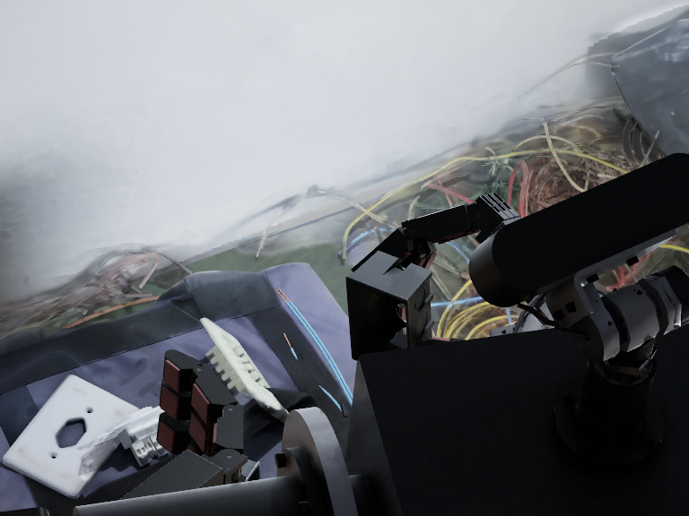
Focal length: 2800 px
* **range to the cream switch plate at <236, 368> (m):** 2.6
* **est. distance the white outlet cover plate at <74, 474> to the black outlet box at <375, 326> (m):** 0.3
* **nearer to lens (the white outlet cover plate at <74, 474> / point <417, 365>):** point <417, 365>
* **the black outlet box at <375, 326> depth estimate (m):** 2.5
* **distance camera to point <599, 260> (m):** 1.7
* **more distant: point <617, 305> or point <409, 270>:** point <409, 270>
* **point <135, 468> depth estimate (m):** 2.6
